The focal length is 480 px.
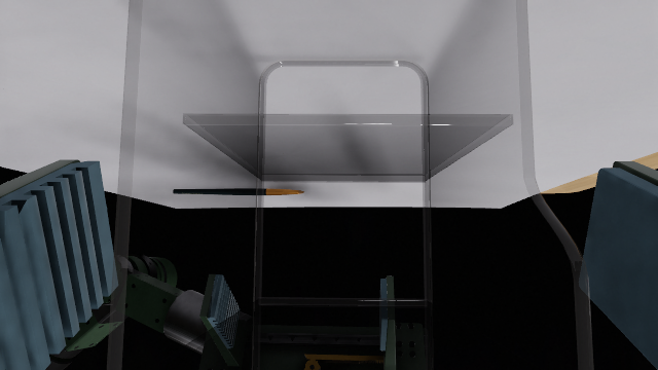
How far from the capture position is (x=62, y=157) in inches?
13.94

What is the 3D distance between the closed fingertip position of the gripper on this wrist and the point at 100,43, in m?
0.12

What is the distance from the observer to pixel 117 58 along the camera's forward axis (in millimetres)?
168

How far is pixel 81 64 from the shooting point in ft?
0.57

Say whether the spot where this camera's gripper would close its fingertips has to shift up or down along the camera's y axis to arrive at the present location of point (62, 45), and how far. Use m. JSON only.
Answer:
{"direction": "up", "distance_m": 0.054}

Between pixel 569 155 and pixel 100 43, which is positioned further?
pixel 569 155

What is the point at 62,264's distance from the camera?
0.07 meters

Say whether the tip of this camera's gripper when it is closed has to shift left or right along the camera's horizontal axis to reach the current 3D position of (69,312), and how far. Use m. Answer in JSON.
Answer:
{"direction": "left", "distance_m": 0.042}

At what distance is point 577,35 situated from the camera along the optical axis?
0.485ft

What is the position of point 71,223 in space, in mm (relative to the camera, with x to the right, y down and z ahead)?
(-40, 6, 73)

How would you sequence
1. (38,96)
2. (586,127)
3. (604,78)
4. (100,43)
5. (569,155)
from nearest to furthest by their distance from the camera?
1. (100,43)
2. (604,78)
3. (38,96)
4. (586,127)
5. (569,155)

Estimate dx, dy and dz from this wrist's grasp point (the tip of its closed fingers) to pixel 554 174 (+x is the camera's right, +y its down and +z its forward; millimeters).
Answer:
(191, -17, 325)

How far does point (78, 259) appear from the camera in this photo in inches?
2.96

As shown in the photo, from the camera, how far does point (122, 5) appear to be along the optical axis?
13.2 cm

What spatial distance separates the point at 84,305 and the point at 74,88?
0.15m

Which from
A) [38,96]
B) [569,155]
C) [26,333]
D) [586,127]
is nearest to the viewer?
[26,333]

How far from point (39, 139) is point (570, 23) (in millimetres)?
294

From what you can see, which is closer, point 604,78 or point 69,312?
point 69,312

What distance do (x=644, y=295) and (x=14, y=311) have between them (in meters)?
0.09

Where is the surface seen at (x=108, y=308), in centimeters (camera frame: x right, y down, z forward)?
(-28.6, 16.1, 61.8)

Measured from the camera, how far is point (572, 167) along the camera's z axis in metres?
0.37

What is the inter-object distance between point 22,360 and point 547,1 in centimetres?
13.9

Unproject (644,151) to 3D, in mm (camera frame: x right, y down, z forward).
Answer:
(209, -22, 315)

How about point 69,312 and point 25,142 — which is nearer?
point 69,312

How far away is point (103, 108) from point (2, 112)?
5.5 cm

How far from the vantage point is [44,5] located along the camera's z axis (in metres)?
0.13
